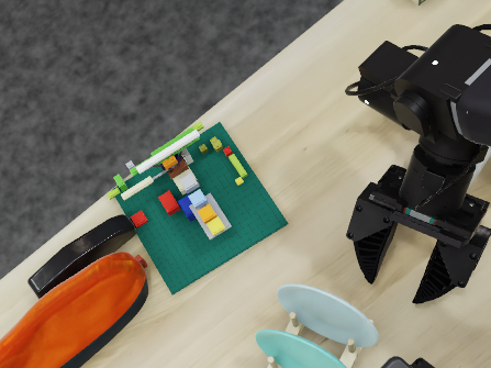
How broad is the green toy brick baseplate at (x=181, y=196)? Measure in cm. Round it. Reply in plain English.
Best guess: 16 cm.

